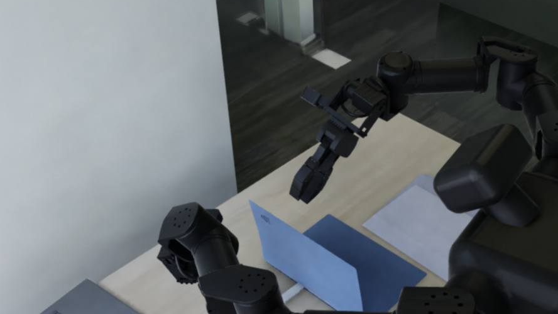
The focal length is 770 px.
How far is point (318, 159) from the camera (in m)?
1.63
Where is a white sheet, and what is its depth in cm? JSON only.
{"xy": [423, 181], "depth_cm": 205.0}
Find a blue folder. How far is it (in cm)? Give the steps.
Position in the image: (366, 286)
Endpoints: (262, 250), (422, 279)
Size in pixels = √((422 - 262)² + (279 - 250)²) = 163 px
Actual size ≈ 37.9 cm
Distance = focal length × actual size / size in pixels = 770 × 37.9 / 163 = 179.0 cm
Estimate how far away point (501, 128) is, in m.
1.20
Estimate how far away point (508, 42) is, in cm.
163.5
